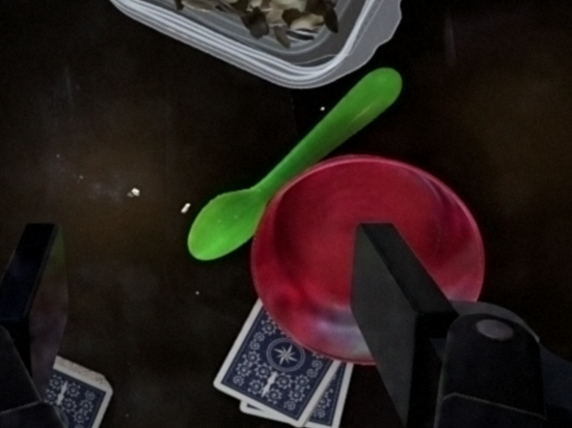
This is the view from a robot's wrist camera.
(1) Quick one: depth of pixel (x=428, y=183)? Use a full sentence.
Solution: In camera coordinates, pixel (x=428, y=183) has a depth of 41.6cm.
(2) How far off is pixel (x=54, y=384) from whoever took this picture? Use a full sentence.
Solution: From the lens, pixel (x=54, y=384) is about 47.9cm away.
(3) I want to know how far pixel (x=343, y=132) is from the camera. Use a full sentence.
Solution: Measured from the camera, pixel (x=343, y=132) is 40.7cm away.
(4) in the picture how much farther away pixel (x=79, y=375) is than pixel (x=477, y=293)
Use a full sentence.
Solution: From the viewpoint, pixel (x=79, y=375) is farther than pixel (x=477, y=293) by approximately 7.6cm.
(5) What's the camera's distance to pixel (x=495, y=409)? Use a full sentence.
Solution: Seen from the camera, pixel (x=495, y=409) lies at a depth of 8.7cm.
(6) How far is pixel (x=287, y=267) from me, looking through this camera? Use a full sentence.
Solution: The depth at pixel (x=287, y=267) is 44.4cm.
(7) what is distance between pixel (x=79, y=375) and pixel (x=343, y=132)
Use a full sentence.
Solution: Measured point to point, pixel (x=79, y=375) and pixel (x=343, y=132) are 24.1cm apart.
